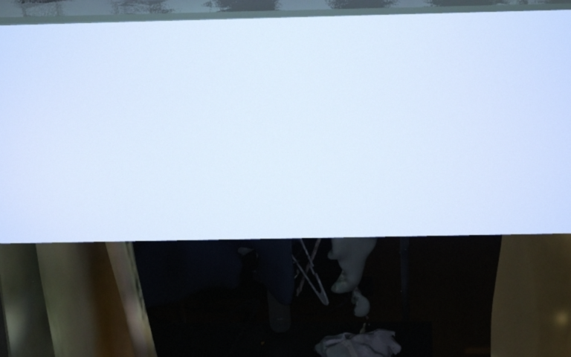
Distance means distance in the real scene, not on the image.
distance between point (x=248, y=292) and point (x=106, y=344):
1.5m
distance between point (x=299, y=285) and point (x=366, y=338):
0.3m
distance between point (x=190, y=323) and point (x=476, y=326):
1.1m
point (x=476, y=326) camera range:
5.3m
